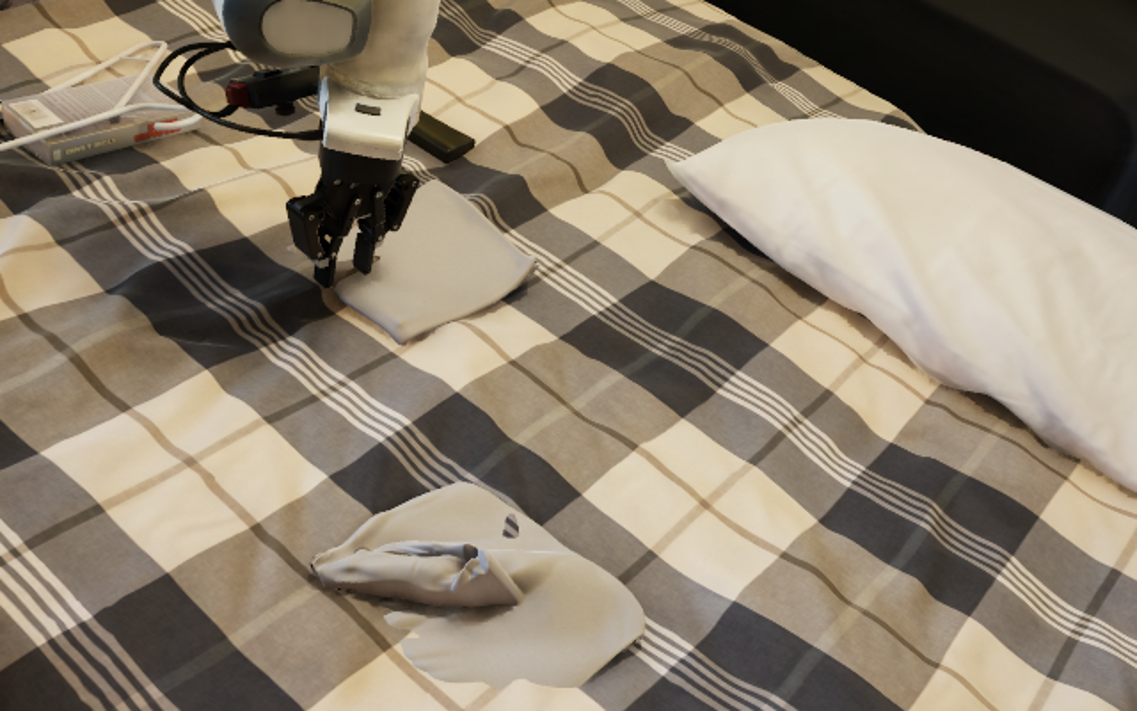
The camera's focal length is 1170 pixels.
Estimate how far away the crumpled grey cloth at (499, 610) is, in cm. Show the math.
Actual size ≈ 21.0 cm
Edges: (368, 520), (592, 675)
Size in the image = √((592 − 368)² + (675 − 520)²) = 272 px
Depth = focal length × actual size / size in the image = 1170 × 21.0 / 272 = 90.3 cm
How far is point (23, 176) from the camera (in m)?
1.147
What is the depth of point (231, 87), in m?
0.984
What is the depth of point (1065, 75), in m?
2.169
